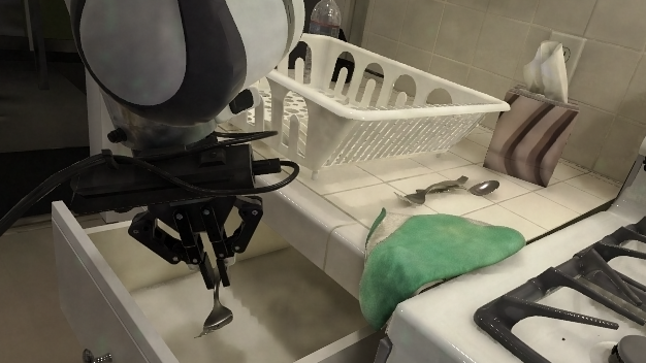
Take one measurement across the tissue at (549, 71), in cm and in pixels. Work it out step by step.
Physical size: about 6.7 cm
Edges: (523, 71), (566, 71)
Size in pixels = 566 - 523 = 43 px
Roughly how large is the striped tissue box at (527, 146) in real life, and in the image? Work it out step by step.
Physical size: about 13.3 cm
Edges: (517, 178), (544, 97)
Size in pixels = sqrt((544 - 517)^2 + (178 - 97)^2) = 85 px
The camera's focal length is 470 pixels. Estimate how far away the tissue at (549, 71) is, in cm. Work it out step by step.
Depth = focal length * physical size / size in pixels = 470 * 6.7 / 43 = 73.2 cm
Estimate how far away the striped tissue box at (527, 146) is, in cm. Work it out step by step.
Depth = focal length * physical size / size in pixels = 470 * 13.3 / 85 = 73.5 cm
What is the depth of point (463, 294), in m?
0.438
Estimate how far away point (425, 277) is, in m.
0.423
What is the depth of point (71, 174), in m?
0.329
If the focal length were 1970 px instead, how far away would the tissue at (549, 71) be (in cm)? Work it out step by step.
Depth = focal length * physical size / size in pixels = 1970 * 6.7 / 43 = 307.0 cm
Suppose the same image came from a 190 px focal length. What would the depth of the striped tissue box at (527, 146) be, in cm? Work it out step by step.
Depth = focal length * physical size / size in pixels = 190 * 13.3 / 85 = 29.7 cm
